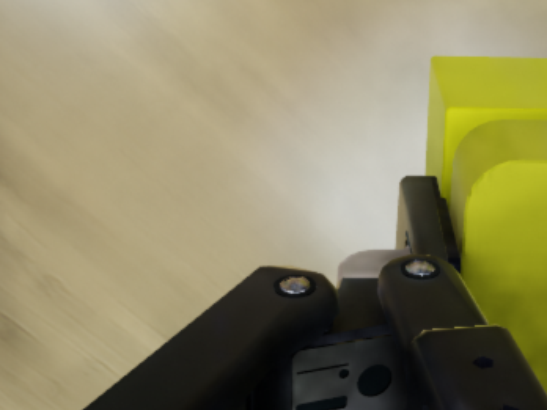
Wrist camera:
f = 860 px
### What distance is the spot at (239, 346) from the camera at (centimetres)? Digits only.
10.7

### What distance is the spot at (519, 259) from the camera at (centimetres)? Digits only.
13.6

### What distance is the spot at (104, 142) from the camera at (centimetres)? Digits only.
28.1

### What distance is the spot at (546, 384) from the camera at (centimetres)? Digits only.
14.5

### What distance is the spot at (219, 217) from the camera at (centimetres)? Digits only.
29.0

